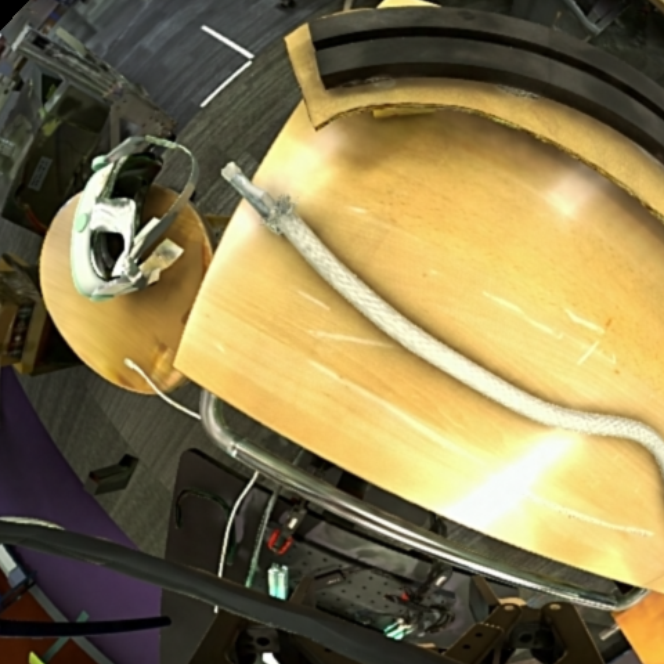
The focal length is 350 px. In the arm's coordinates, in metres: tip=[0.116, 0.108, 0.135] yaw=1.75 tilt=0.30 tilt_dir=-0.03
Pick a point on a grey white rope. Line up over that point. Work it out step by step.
Grey white rope: pixel (588, 422)
Spot straight below the gripper: (398, 485)
Error right in the image ≈ 0.161 m
Error up in the image ≈ 0.063 m
Image right, in the arm's axes = (cos(yaw), sin(yaw)) = (cos(1.75), sin(1.75)) = (-0.178, 0.984)
Image up, in the arm's axes = (-sin(yaw), cos(yaw)) = (-0.984, -0.178)
Move = error right × image right + error up × image up = 0.161 × (-0.178, 0.984) + 0.063 × (-0.984, -0.178) = (-0.091, 0.147) m
Target = tip + move = (0.116, 0.108) + (-0.091, 0.147) = (0.025, 0.255) m
Length of the move = √((-0.091)² + 0.147²) = 0.173 m
Lined up before the move (within 0.02 m)? 0.173 ≥ 0.02, so no
